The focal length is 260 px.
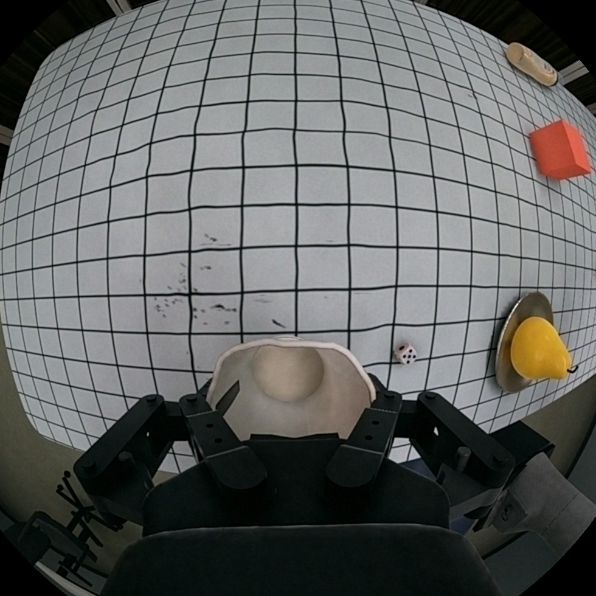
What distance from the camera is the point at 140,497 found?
48mm

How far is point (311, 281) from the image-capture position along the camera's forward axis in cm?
21.8

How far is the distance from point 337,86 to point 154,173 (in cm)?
19.9

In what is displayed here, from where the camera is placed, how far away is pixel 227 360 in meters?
0.10

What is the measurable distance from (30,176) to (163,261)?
26.2cm

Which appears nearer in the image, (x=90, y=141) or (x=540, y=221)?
(x=90, y=141)

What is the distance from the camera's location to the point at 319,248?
0.705ft

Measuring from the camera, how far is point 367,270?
221 millimetres

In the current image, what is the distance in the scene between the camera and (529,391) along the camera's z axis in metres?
0.26

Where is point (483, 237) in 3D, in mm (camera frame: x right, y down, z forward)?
(203, -66, 225)

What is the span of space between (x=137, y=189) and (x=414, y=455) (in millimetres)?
423

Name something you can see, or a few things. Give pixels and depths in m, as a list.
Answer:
- yellow pear (533, 339): 0.204 m
- orange-red cube (544, 155): 0.201 m

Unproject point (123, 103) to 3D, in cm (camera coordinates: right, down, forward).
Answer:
(-19.1, -21.5, 17.8)

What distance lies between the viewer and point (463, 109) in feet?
0.67

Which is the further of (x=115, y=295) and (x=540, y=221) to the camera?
(x=540, y=221)

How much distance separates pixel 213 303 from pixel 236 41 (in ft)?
0.96

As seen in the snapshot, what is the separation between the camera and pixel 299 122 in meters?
0.20
